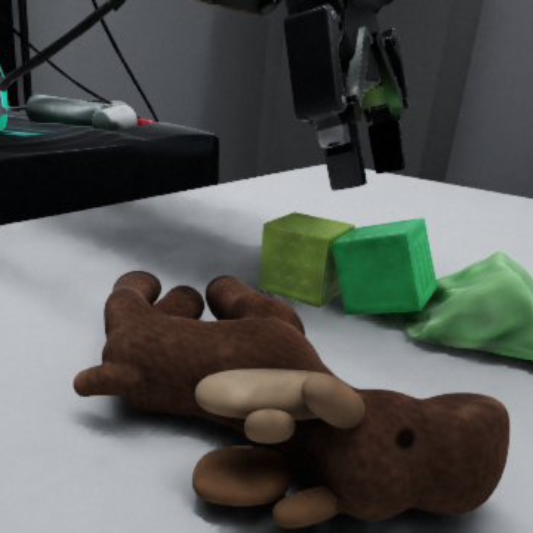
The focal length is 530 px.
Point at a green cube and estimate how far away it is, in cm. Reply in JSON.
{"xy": [388, 249], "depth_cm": 35.8}
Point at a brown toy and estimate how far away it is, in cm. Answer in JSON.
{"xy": [391, 443], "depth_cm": 18.8}
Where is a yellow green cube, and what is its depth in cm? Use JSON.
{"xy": [296, 271], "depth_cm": 39.8}
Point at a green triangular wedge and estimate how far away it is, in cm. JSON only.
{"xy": [495, 320], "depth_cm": 32.4}
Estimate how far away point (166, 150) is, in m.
0.776
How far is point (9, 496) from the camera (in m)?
0.208
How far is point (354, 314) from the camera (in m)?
0.384
